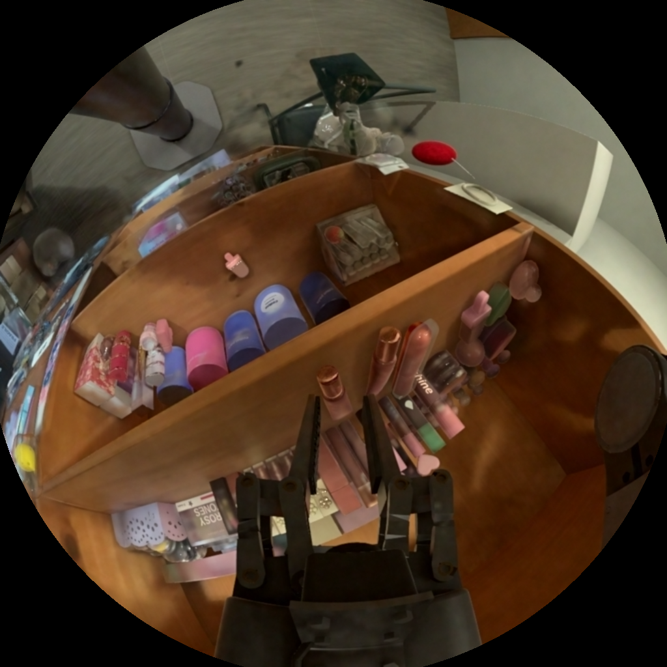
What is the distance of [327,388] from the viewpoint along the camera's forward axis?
16.3 cm

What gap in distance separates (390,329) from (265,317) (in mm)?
356

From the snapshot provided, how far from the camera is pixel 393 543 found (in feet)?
0.198

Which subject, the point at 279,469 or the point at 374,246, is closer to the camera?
the point at 279,469

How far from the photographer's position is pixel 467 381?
11.50 inches

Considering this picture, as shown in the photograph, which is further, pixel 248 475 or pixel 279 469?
pixel 279 469

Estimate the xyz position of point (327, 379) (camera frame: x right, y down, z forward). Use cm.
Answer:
(-0.4, 3.1, 16.1)

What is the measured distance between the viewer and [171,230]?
562 mm

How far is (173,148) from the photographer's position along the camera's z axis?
0.809m

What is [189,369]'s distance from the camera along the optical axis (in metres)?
0.431

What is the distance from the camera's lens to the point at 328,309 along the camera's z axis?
49.7 cm

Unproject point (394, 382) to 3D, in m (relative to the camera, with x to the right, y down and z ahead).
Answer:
(0.064, 0.051, 0.241)

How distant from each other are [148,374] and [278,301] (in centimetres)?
32.5

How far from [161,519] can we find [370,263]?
662mm

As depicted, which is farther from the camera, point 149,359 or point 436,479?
point 149,359

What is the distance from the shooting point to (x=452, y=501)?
0.073m

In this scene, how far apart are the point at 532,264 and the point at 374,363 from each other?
0.770 feet
